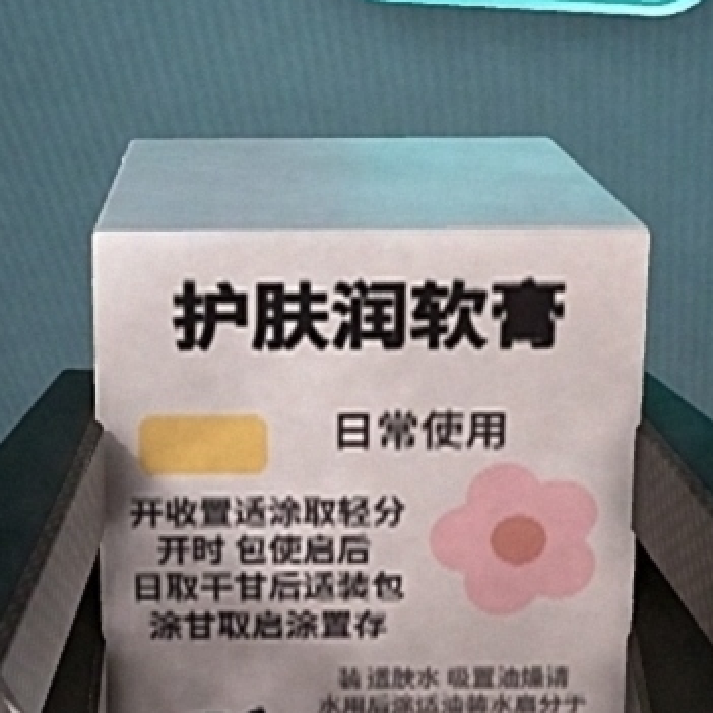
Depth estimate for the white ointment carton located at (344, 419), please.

Roughly 13.3 cm.

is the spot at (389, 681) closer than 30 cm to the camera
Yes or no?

yes

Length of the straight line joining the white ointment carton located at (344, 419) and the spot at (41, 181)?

13.3 cm

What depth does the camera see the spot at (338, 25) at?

Its depth is about 23.2 cm.

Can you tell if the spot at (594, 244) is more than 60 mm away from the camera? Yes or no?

yes

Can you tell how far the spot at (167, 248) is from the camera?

12.8 cm.

